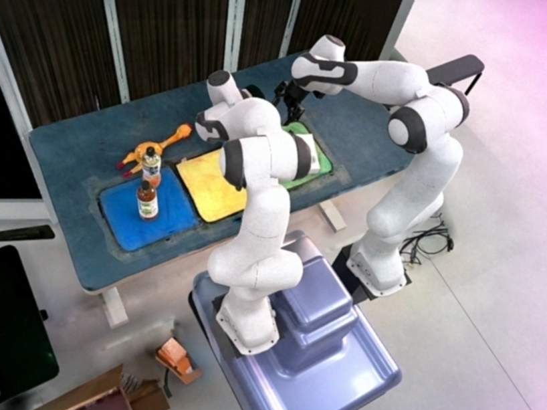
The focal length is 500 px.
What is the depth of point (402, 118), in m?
1.195
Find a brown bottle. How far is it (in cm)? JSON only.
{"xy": [145, 200], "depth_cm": 165.4}
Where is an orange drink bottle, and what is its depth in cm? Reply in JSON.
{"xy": [154, 179], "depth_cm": 178.8}
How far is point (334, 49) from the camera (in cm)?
152.1
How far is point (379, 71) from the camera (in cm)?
128.9
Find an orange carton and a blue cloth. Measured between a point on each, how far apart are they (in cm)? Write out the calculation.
Orange carton: pixel (182, 368), depth: about 221.6 cm
Blue cloth: pixel (129, 238), depth: about 173.6 cm
Offset in the image plane: about 61.4 cm
Depth offset = 221.6 - 173.6 = 48.0 cm
Straight-line distance = sqrt(offset in the image plane^2 + depth offset^2) = sqrt(61.4^2 + 48.0^2) = 77.9 cm
